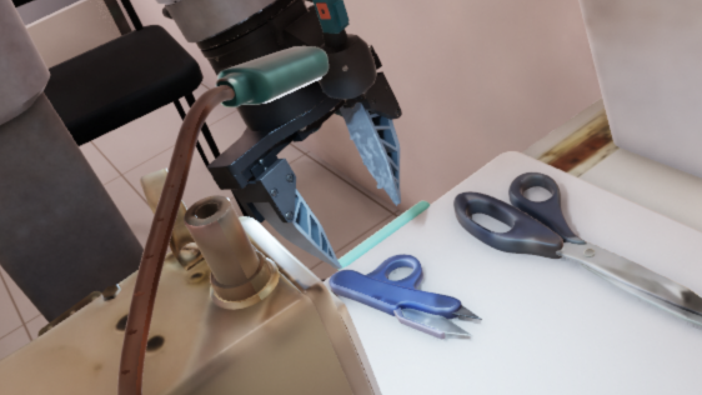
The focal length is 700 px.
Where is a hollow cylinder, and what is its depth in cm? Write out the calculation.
Location: (205, 228)
Edge pixels: (201, 199), (242, 281)
Apparent size = sqrt((242 - 201)**2 + (281 - 199)**2) = 92 px
Physical size ~ 3.0 cm
Depth = focal length * physical size / apparent size = 700 * 3.0 / 92 = 22.8 cm
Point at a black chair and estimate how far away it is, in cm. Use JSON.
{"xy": [116, 75], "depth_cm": 169.1}
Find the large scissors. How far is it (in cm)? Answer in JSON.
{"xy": [551, 236], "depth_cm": 50.4}
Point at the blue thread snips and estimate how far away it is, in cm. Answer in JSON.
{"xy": [396, 299], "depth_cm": 50.0}
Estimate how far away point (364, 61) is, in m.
0.38
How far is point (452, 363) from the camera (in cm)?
46.2
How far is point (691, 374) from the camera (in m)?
0.42
